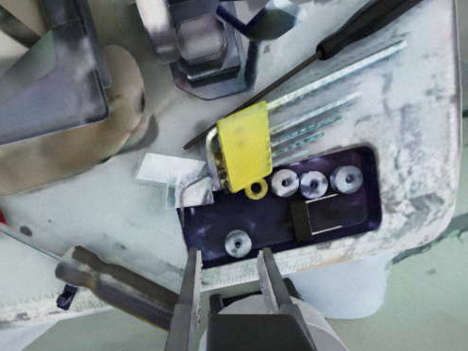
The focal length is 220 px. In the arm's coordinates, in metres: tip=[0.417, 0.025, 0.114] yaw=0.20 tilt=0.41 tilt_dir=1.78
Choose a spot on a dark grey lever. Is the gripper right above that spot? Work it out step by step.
Dark grey lever: at (66, 65)
Spot straight below the gripper: (224, 231)
Offset right in the picture ≈ -0.073 m
Offset up in the picture ≈ 0.096 m
Picture right, in the arm's axes = (cos(yaw), sin(yaw)) = (cos(0.20), sin(0.20)) = (0.980, 0.199)
Picture up, in the arm's axes = (-sin(yaw), cos(yaw)) = (-0.199, 0.980)
Move = offset right * picture right + offset up * picture up = -0.073 * (0.980, 0.199) + 0.096 * (-0.199, 0.980) = (-0.091, 0.080) m
New position = tip + move = (0.417, 0.025) + (-0.091, 0.080) = (0.326, 0.105) m
Distance to move = sqrt((-0.091)^2 + 0.080^2) = 0.121 m
Lined up (within 0.02 m)? 0.121 >= 0.02, so no
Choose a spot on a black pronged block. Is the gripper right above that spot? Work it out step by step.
Black pronged block: at (303, 233)
Spot straight below the gripper: (224, 231)
Offset right in the picture ≈ 0.065 m
Offset up in the picture ≈ 0.000 m
Picture right, in the arm's axes = (cos(yaw), sin(yaw)) = (cos(0.20), sin(0.20)) = (0.980, 0.199)
Picture up, in the arm's axes = (-sin(yaw), cos(yaw)) = (-0.199, 0.980)
Move = offset right * picture right + offset up * picture up = 0.065 * (0.980, 0.199) + 0.000 * (-0.199, 0.980) = (0.064, 0.013) m
New position = tip + move = (0.417, 0.025) + (0.064, 0.013) = (0.481, 0.038) m
Distance to move = sqrt(0.064^2 + 0.013^2) = 0.065 m
Lined up (within 0.02 m)? 0.065 >= 0.02, so no
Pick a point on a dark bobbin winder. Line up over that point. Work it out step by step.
Dark bobbin winder: at (186, 29)
Spot straight below the gripper: (224, 231)
Offset right in the picture ≈ -0.025 m
Offset up in the picture ≈ 0.132 m
Picture right, in the arm's axes = (cos(yaw), sin(yaw)) = (cos(0.20), sin(0.20)) = (0.980, 0.199)
Picture up, in the arm's axes = (-sin(yaw), cos(yaw)) = (-0.199, 0.980)
Move = offset right * picture right + offset up * picture up = -0.025 * (0.980, 0.199) + 0.132 * (-0.199, 0.980) = (-0.051, 0.124) m
New position = tip + move = (0.417, 0.025) + (-0.051, 0.124) = (0.366, 0.149) m
Distance to move = sqrt((-0.051)^2 + 0.124^2) = 0.134 m
Lined up before the move (within 0.02 m)? 0.134 >= 0.02, so no
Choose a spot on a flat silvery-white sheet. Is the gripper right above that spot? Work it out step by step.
Flat silvery-white sheet: at (151, 167)
Spot straight below the gripper: (224, 231)
Offset right in the picture ≈ -0.056 m
Offset up in the picture ≈ 0.054 m
Picture right, in the arm's axes = (cos(yaw), sin(yaw)) = (cos(0.20), sin(0.20)) = (0.980, 0.199)
Picture up, in the arm's axes = (-sin(yaw), cos(yaw)) = (-0.199, 0.980)
Move = offset right * picture right + offset up * picture up = -0.056 * (0.980, 0.199) + 0.054 * (-0.199, 0.980) = (-0.066, 0.042) m
New position = tip + move = (0.417, 0.025) + (-0.066, 0.042) = (0.351, 0.067) m
Distance to move = sqrt((-0.066)^2 + 0.042^2) = 0.078 m
Lined up (within 0.02 m)? 0.078 >= 0.02, so no
